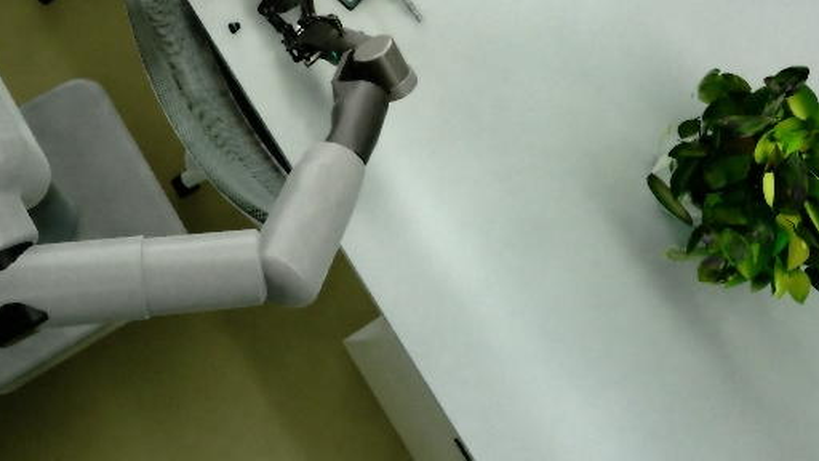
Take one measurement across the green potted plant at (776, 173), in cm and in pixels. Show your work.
Physical size ~ 30.9 cm
Opposite edges: (747, 280), (805, 67)
Apparent size = sqrt((805 - 747)**2 + (280 - 67)**2) = 221 px
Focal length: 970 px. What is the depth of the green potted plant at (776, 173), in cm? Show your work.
Depth = focal length * physical size / apparent size = 970 * 30.9 / 221 = 135.6 cm
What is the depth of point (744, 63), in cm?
164.3
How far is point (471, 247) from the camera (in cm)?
150.6
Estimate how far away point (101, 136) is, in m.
1.961
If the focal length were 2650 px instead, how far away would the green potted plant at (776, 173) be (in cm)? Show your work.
Depth = focal length * physical size / apparent size = 2650 * 30.9 / 221 = 370.5 cm
